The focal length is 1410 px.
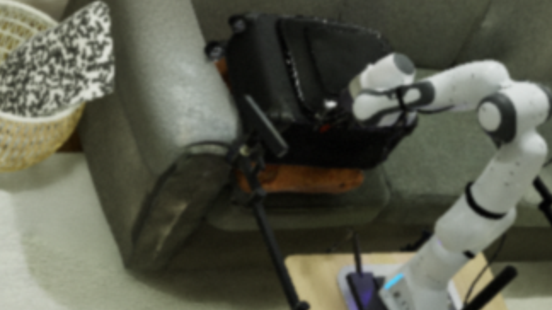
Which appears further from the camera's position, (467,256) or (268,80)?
(268,80)

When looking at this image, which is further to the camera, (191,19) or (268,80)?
(191,19)

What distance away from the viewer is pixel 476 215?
337.3 centimetres

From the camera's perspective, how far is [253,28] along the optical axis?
395.0 cm

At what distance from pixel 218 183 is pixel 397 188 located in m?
0.657

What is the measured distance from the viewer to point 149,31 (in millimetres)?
3989

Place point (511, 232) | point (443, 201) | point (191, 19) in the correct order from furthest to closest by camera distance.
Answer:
point (511, 232) > point (443, 201) > point (191, 19)

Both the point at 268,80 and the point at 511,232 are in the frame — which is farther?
the point at 511,232

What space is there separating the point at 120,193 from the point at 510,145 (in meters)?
1.389

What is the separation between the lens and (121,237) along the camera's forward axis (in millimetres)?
4270

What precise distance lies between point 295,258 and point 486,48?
1.601m

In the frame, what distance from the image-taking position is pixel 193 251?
14.036ft

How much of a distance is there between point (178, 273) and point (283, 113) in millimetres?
827

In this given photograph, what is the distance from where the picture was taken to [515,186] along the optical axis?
130.68 inches

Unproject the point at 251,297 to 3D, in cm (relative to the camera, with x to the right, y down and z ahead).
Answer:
(-7.8, 45.0, 447.5)

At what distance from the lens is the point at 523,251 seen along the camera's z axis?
16.608 ft

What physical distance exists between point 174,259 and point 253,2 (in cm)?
82.3

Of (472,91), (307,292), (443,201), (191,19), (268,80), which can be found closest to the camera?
(472,91)

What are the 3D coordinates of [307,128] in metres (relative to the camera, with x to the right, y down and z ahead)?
(0.086, -0.072, 3.863)

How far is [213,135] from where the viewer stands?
3870mm

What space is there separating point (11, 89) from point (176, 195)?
595 mm

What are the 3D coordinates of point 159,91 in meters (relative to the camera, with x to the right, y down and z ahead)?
(-0.320, -0.175, 3.898)

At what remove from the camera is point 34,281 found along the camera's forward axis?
4121 millimetres
